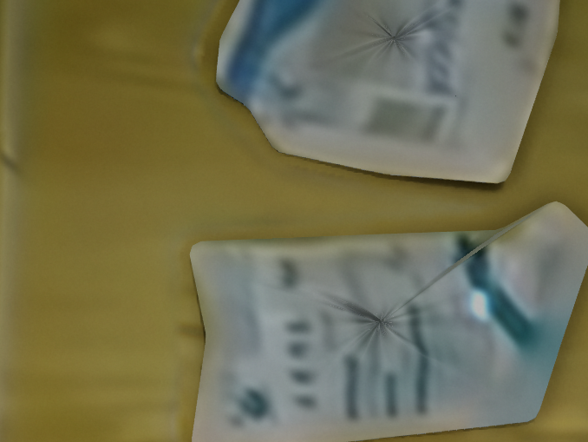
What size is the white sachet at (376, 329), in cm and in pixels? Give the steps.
True size ≈ 12.2 cm
Edges: (204, 349), (573, 308)
Size in pixels = √((573 - 204)² + (349 - 308)²) = 371 px
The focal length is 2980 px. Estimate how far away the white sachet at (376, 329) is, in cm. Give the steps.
Depth = focal length × true size / size in pixels = 2980 × 12.2 / 371 = 98.0 cm
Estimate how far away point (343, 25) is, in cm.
101.8
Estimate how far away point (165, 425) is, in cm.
97.1
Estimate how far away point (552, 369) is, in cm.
98.1
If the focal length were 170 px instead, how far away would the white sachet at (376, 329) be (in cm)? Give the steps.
Depth = focal length × true size / size in pixels = 170 × 12.2 / 371 = 5.6 cm
